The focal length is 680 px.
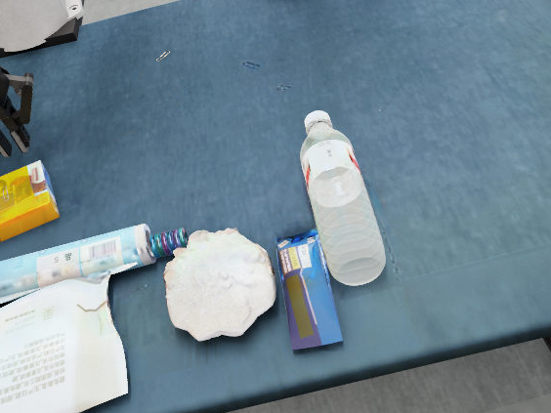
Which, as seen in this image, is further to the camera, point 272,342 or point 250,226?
point 250,226

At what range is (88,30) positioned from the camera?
1.149m

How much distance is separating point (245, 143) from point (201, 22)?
30.6cm

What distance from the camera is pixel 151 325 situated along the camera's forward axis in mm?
734

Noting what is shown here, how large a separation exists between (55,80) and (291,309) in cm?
60.5

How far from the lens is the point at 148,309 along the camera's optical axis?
2.460ft

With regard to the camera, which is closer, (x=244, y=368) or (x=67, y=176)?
(x=244, y=368)

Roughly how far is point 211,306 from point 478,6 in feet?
2.007

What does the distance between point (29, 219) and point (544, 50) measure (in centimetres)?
69.9

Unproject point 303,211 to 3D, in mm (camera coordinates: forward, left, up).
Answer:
(797, -32, -6)

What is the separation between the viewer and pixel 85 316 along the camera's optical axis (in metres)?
0.729

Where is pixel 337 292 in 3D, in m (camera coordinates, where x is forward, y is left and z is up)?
(0.715, -0.065, -0.090)

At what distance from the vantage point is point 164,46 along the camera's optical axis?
107.5cm

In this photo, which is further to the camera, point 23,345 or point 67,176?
point 67,176

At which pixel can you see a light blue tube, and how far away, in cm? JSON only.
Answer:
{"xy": [113, 251], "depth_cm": 75.8}

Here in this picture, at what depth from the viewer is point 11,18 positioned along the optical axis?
1095 mm

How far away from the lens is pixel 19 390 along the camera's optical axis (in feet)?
2.214

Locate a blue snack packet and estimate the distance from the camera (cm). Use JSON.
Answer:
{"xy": [297, 284], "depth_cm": 70.4}

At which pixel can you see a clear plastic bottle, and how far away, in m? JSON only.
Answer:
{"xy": [360, 241], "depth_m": 0.676}

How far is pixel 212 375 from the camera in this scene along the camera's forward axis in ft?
2.235
